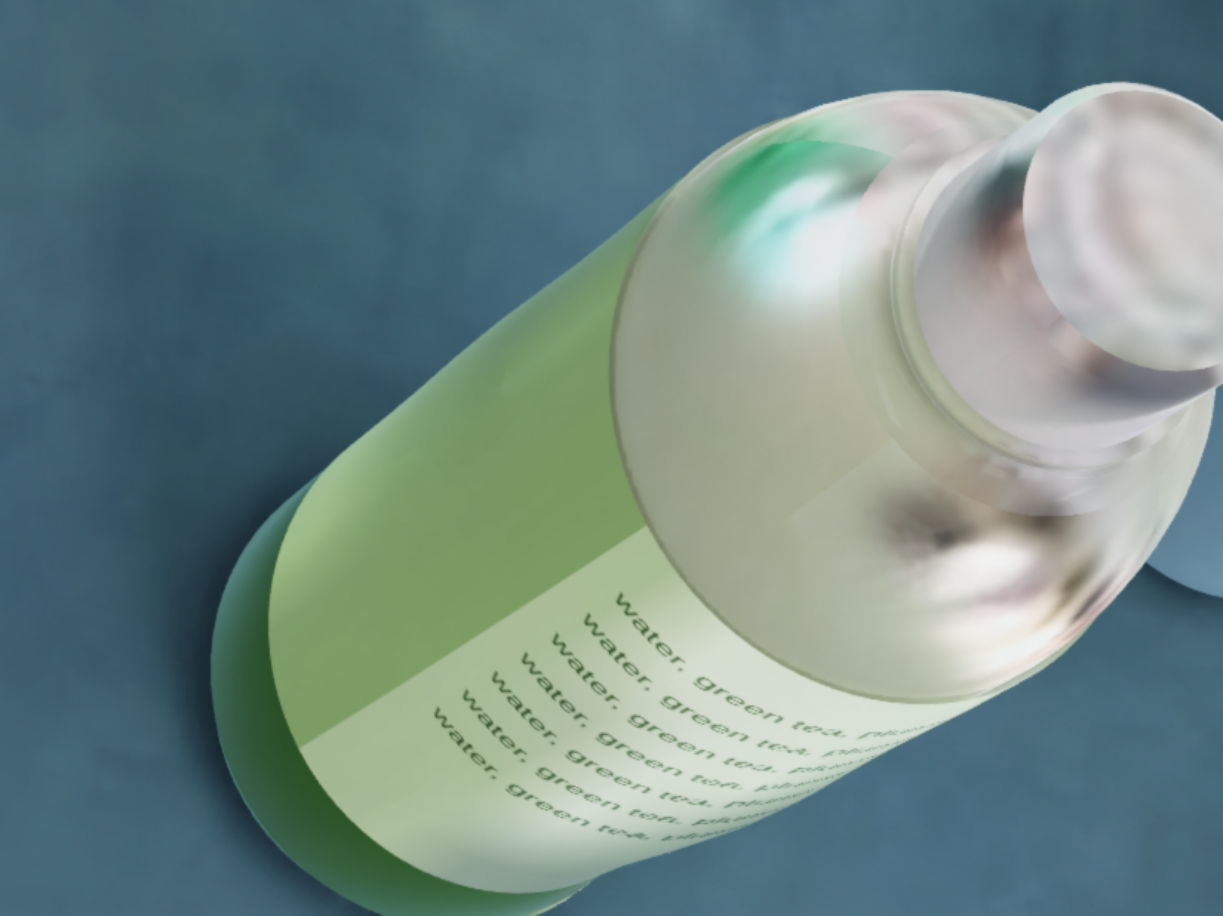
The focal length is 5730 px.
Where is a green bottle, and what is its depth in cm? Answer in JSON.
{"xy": [755, 445], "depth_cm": 54.6}
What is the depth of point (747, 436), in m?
0.547
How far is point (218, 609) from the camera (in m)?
0.689
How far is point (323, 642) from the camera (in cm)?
64.8
